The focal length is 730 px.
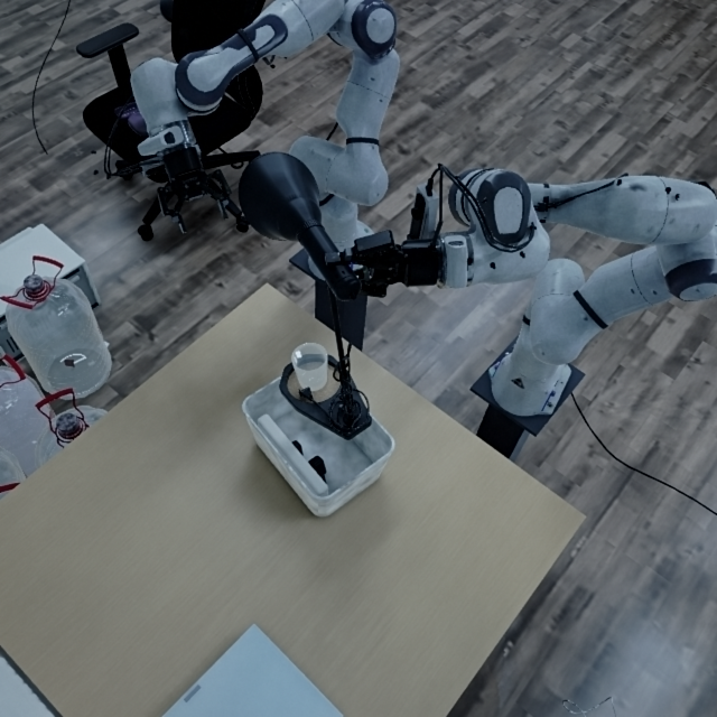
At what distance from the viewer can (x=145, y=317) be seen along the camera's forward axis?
9.328 ft

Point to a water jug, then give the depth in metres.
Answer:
[53, 314], 2.294 metres

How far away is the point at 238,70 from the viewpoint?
4.719 ft

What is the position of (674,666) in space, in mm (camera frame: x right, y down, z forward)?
(971, 943, 2233)

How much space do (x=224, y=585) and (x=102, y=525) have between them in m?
0.305

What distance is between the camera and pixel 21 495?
162.2cm

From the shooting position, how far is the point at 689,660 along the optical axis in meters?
2.245

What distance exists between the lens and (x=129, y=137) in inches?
109.18

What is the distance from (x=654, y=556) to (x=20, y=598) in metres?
1.926

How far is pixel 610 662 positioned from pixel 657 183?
1.649 meters

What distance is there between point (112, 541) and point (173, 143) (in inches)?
33.51

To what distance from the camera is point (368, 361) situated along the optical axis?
1871mm

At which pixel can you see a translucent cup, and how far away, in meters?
(309, 357), 1.543 meters

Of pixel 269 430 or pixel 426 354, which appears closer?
pixel 269 430

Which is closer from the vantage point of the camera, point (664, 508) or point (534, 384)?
point (534, 384)

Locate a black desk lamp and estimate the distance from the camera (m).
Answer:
(288, 199), 1.186 m

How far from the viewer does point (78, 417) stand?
6.737 ft

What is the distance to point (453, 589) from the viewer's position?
1560mm

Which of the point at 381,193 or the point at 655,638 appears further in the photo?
the point at 655,638

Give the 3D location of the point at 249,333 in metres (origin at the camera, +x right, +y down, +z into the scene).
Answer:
(-0.285, -0.066, 1.899)
